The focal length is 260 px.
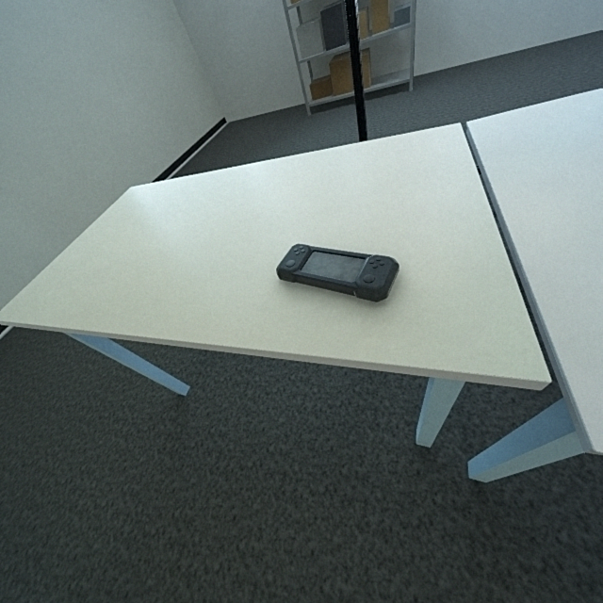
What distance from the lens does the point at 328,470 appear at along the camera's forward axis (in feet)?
2.995

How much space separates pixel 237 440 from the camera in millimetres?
1065

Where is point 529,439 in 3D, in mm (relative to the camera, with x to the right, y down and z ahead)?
(385, 233, 437)

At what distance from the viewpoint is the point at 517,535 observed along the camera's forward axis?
27.59 inches

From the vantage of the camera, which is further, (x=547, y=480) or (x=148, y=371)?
(x=148, y=371)

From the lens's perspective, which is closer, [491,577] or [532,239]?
[532,239]

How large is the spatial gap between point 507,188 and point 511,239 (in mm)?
135

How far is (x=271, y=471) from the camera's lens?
96.1 cm

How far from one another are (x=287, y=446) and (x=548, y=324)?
93.8 centimetres

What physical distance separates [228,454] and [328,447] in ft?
1.345

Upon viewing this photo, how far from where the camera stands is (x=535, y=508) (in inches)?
28.41

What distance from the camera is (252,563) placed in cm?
81.8

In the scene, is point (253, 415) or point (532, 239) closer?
point (532, 239)

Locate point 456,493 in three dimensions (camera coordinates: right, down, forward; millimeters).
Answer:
(471, 583, 785)

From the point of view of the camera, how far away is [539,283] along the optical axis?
1.125ft

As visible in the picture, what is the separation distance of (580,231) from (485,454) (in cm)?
56.7

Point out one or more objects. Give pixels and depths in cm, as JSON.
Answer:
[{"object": "black handheld controller", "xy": [350, 273], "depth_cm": 41.6}]

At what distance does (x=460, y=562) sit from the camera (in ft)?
2.296
